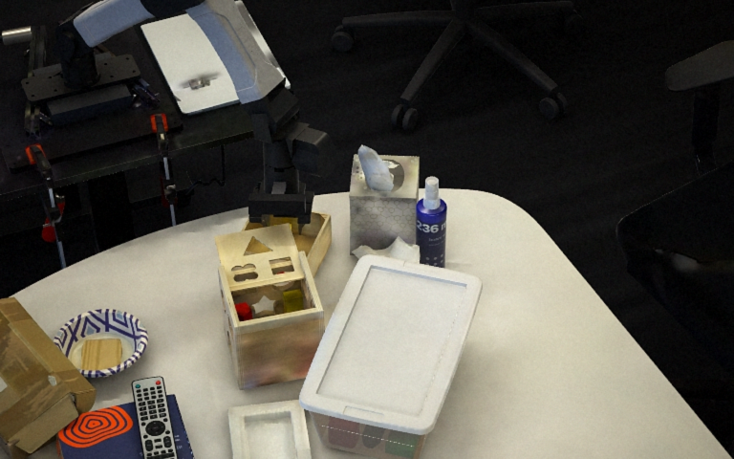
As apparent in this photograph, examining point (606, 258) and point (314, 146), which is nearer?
point (314, 146)

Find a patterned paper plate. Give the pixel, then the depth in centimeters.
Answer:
[97, 326], 268.4 centimeters

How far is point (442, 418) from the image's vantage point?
255.0cm

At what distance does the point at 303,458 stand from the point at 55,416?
1.239 ft

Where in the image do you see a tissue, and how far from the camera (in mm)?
(375, 173), 2724 mm

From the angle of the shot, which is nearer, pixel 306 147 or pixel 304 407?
pixel 304 407

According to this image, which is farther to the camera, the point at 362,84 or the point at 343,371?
the point at 362,84

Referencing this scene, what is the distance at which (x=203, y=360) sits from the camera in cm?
264.8

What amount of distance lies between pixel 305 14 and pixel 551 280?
2086mm

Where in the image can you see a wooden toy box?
[258, 360]

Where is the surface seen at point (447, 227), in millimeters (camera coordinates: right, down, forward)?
(140, -4, 2879)

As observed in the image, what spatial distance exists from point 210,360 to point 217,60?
0.615 metres

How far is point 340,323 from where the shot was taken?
2.531m

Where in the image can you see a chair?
(462,32)

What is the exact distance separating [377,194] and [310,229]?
0.541 feet

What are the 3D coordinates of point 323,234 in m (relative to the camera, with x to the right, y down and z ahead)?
(-0.073, 0.009, 2.790)

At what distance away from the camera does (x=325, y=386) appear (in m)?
2.442

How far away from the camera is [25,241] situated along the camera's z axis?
3.985 meters

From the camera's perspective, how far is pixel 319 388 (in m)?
2.439

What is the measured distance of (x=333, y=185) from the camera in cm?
412.5

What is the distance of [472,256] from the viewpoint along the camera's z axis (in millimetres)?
2821

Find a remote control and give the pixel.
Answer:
(150, 403)
